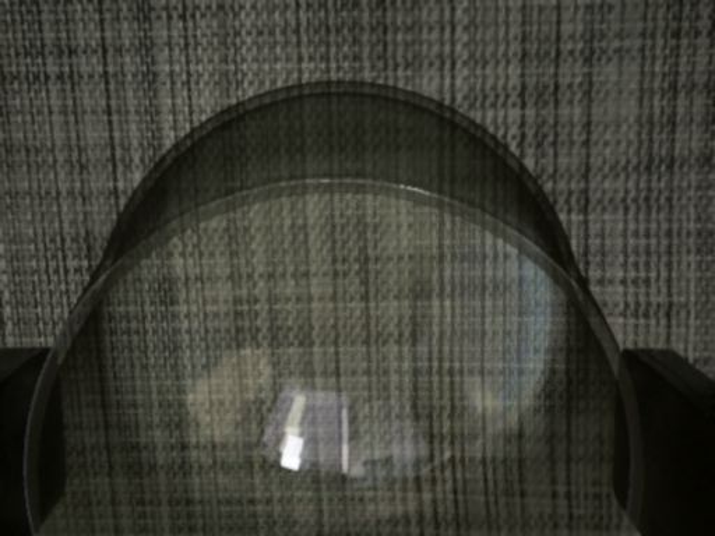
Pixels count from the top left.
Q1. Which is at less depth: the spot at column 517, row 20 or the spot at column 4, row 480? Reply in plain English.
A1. The spot at column 4, row 480 is in front.

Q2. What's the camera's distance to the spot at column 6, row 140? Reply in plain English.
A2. Around 0.21 m.

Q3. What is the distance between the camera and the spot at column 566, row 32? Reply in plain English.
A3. I'd say 0.21 m.

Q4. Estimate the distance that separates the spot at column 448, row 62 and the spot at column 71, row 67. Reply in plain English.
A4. Straight line: 0.10 m.

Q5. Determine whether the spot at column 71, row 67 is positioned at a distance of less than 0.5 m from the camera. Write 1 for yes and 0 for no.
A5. 1

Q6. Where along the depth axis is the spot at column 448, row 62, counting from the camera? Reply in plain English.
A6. 0.21 m, roughly.

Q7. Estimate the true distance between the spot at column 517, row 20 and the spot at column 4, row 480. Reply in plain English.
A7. About 0.16 m.

